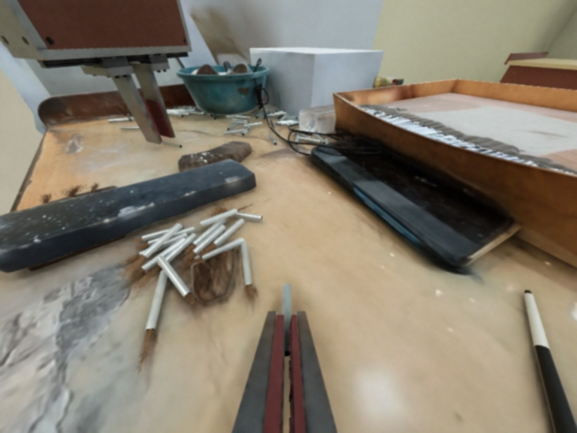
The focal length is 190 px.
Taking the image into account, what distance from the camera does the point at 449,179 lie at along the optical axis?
163 millimetres

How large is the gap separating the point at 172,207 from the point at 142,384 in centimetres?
10.5

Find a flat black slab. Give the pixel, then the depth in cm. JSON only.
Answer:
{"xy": [394, 180], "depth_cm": 17.6}

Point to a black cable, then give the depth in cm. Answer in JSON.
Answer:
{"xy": [260, 103], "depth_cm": 34.5}

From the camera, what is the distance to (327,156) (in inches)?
8.42

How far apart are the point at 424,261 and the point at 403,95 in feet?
1.008

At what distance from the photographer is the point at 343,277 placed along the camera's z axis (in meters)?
0.116

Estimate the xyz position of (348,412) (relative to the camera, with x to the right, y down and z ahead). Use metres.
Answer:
(0.024, 0.077, 0.074)

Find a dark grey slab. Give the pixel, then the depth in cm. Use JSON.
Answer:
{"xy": [93, 218], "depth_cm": 12.4}

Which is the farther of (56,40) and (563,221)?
(56,40)

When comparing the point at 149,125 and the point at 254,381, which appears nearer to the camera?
the point at 254,381

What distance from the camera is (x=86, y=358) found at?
87 mm

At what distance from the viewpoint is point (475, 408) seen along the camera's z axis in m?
0.075

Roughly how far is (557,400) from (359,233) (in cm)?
10.4

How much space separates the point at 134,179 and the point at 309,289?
0.209 metres

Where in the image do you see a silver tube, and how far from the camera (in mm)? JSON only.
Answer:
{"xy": [146, 253], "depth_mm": 119}

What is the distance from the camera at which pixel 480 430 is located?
0.233ft

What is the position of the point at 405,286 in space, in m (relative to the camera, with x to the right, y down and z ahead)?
(0.069, 0.041, 0.112)

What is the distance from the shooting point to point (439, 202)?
152 mm

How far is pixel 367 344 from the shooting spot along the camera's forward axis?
0.298 ft

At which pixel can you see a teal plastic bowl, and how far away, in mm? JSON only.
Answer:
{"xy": [215, 97], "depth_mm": 324}

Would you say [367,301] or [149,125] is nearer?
[367,301]
